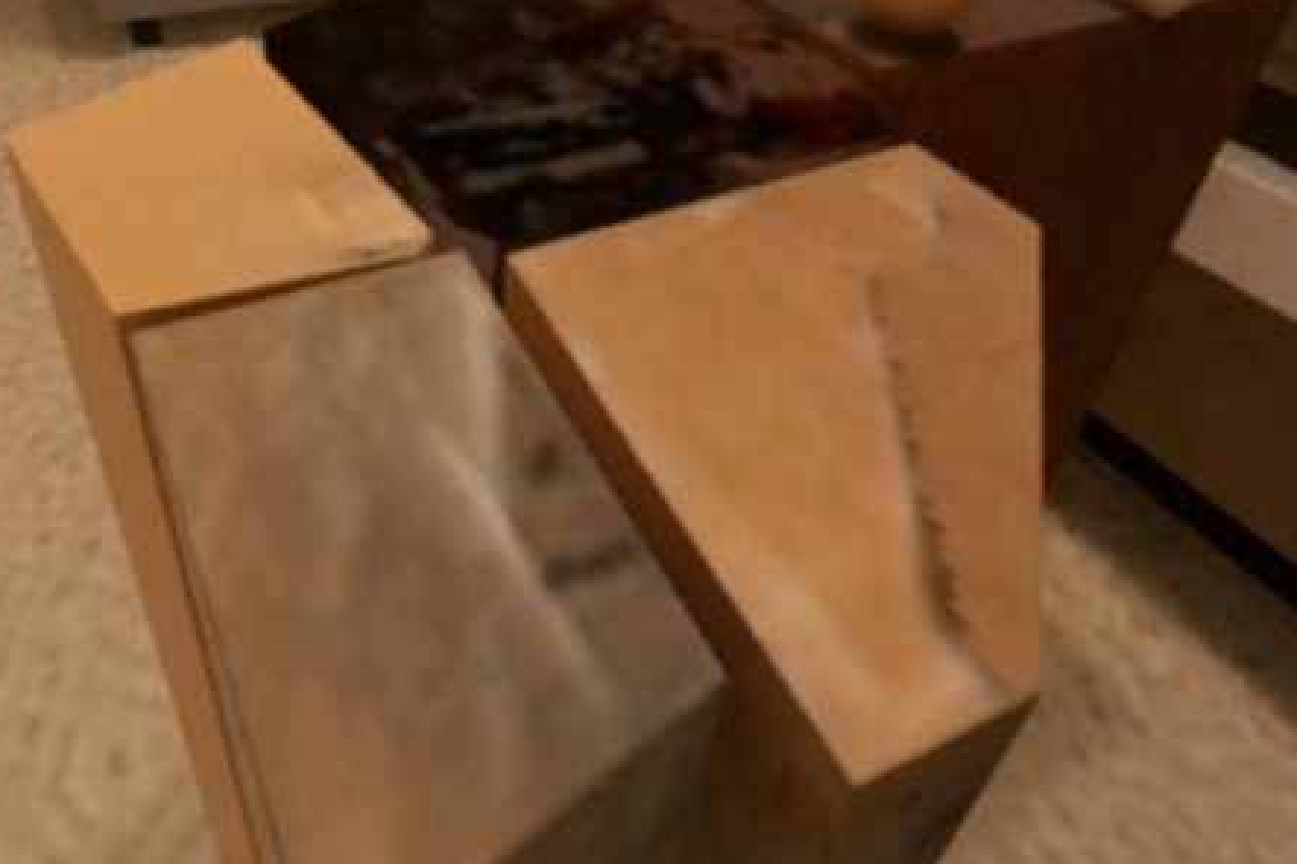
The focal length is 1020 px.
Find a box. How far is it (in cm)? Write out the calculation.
Pixel: (551, 719)
Opposite edges: (208, 654), (643, 544)
Size in the image = sqrt((643 - 208)**2 + (654 - 544)**2) = 449 px
Actual size ~ 8.0 cm
Depth = focal length * actual size / size in the image = 1020 * 8.0 / 449 = 18.2 cm
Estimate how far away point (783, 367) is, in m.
0.241
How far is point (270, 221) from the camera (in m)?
0.276
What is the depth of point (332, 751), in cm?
15.9
